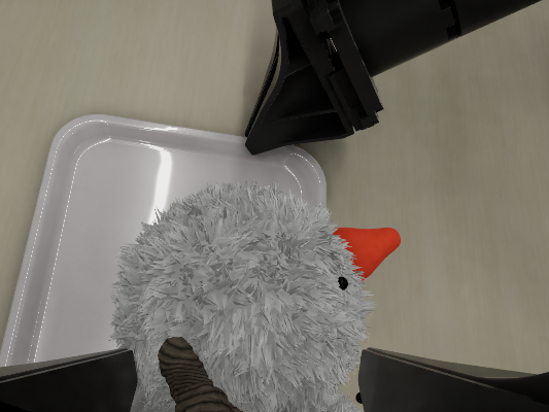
How far away does the surface at [296, 20] sit from the point where this was shot (mm)? Leave out the unit. Answer: 274
Where along the depth axis is the plush snowman near [278, 275], counting from the camera (mm)? Leave out the unit. Answer: 176
Who's farther from the camera here, the surface at [271, 16] or the surface at [109, 233]? Answer: surface at [271, 16]
Compared with the surface at [254, 174], is the surface at [315, 327] farther from the camera? Answer: No
If I'm looking through this camera, how far away is the surface at [157, 123] (mm)? Leave out the unit. Answer: 359
